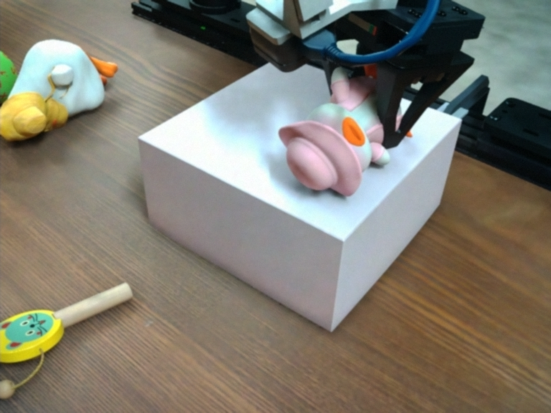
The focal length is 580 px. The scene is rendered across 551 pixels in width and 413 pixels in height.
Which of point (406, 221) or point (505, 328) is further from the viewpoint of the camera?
point (406, 221)

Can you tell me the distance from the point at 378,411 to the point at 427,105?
0.683 ft

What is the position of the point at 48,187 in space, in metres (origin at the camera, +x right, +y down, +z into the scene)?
(-0.213, -0.018, 0.546)

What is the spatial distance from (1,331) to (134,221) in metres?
0.149

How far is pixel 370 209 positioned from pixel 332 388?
12.3 centimetres

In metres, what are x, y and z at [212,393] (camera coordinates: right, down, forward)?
(-0.042, 0.124, 0.385)

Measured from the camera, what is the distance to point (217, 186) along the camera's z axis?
41.8cm

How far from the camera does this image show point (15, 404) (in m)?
0.375

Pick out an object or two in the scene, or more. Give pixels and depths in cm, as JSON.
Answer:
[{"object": "white duck toy", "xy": [326, 159], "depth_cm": 36.8}]

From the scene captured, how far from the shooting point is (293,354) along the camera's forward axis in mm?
411

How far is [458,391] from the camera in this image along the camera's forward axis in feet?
1.286

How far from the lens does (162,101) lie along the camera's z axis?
67.4 cm

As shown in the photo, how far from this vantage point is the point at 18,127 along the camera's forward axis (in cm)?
56.2

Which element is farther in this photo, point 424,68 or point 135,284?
point 135,284

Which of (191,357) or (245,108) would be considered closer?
(191,357)

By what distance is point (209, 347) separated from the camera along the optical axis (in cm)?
41.3

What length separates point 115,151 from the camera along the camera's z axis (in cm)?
59.4

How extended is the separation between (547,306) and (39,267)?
0.403m
